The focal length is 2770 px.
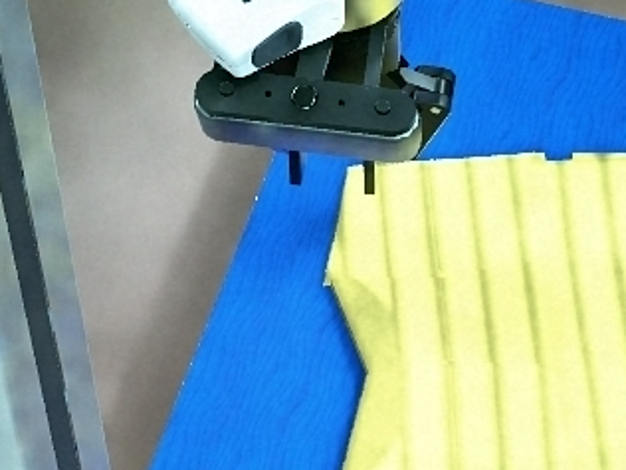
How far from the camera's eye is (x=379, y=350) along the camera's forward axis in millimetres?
1606

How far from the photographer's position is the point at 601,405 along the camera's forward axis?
61.91 inches

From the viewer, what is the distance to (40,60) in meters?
1.878

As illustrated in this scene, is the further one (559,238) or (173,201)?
(173,201)

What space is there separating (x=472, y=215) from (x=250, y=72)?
265 millimetres

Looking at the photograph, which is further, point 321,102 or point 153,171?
point 153,171

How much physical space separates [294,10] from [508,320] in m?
0.278

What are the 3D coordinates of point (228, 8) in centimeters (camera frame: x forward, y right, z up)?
(143.8, -4.4, 11.7)

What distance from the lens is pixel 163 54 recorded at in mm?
1878

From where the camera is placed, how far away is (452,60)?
68.63 inches

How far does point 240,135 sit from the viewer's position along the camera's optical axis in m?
1.468

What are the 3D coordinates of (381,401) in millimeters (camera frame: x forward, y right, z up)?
(1584, 39, -95)

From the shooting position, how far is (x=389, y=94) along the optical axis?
4.746 feet

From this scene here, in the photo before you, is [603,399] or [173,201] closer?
[603,399]

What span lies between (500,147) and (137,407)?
0.904 ft

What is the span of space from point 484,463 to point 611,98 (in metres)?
0.284

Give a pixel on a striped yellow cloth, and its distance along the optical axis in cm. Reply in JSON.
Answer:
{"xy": [561, 389], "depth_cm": 158.4}

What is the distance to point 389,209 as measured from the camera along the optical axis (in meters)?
1.667
